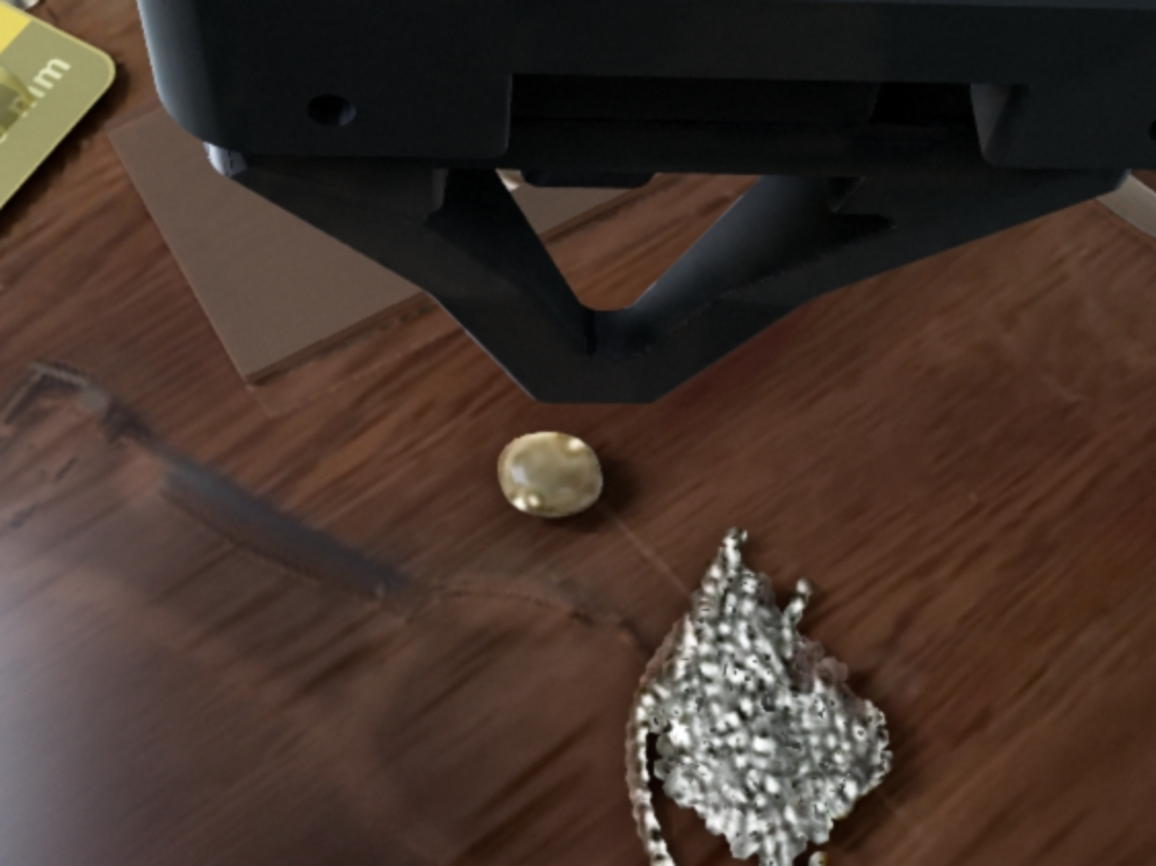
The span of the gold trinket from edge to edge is 1.4 centimetres.
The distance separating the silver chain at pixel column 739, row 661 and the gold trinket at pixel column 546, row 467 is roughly 3.7 centimetres.
